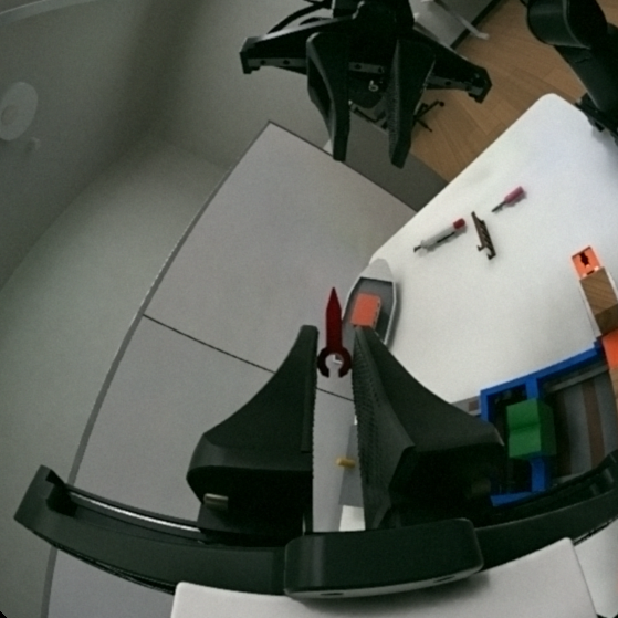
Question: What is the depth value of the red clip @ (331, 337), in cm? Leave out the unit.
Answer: 11.5

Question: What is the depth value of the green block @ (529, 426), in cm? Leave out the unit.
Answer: 18.9

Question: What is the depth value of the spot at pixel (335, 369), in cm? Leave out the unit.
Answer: 61.7

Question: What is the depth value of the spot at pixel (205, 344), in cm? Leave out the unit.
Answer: 50.8

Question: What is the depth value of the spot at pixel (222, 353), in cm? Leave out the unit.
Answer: 51.6

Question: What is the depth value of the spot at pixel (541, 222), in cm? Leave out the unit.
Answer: 32.8

